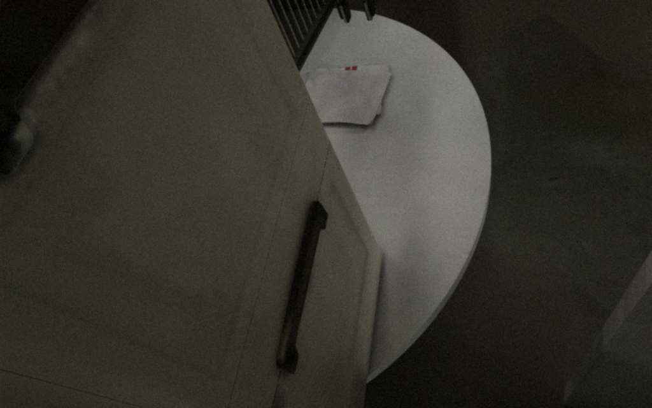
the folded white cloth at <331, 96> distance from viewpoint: 872 millimetres
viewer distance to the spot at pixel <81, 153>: 183 millimetres
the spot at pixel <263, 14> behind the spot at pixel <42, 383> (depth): 160 millimetres
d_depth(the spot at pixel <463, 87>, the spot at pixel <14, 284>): 640 millimetres
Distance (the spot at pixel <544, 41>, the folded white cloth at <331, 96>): 1295 millimetres
